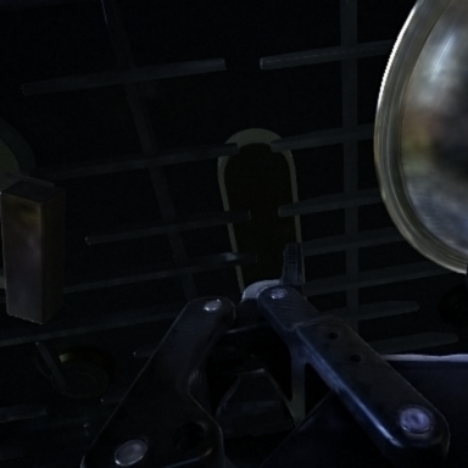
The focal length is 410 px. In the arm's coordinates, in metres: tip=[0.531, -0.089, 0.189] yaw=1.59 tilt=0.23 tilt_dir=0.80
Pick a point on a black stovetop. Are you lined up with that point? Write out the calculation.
Black stovetop: at (67, 328)
Spot straight below the gripper: (299, 110)
Gap right in the picture ≈ -0.223 m
Gap up in the picture ≈ -0.163 m
Picture right, in the arm's axes = (cos(yaw), sin(yaw)) = (cos(1.59), sin(1.59)) = (-0.019, 1.000)
Picture up, in the arm's axes = (-sin(yaw), cos(yaw)) = (-1.000, -0.019)
Move = gap right * picture right + gap up * picture up = -0.223 * (-0.019, 1.000) + (-0.163) * (-1.000, -0.019) = (0.167, -0.220) m
Goal = tip + move = (0.531, -0.089) + (0.167, -0.220) = (0.698, -0.309) m
Distance to move = sqrt(0.167^2 + (-0.220)^2) = 0.276 m
Lined up (within 0.02 m)? 0.276 >= 0.02, so no
